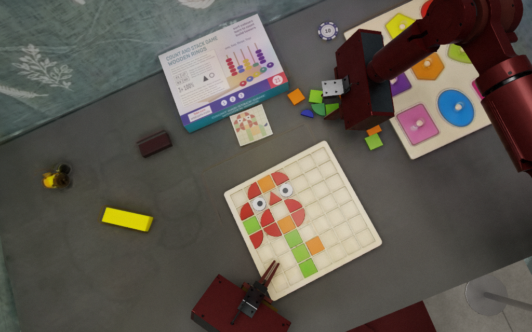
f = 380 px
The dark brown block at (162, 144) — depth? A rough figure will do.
Its depth is about 74cm.

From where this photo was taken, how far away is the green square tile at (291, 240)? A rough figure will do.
Roughly 69cm.

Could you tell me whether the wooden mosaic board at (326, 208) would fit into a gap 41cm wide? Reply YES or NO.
YES

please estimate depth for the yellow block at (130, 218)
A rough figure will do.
72cm, roughly.

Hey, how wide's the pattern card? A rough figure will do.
Maybe 7cm.

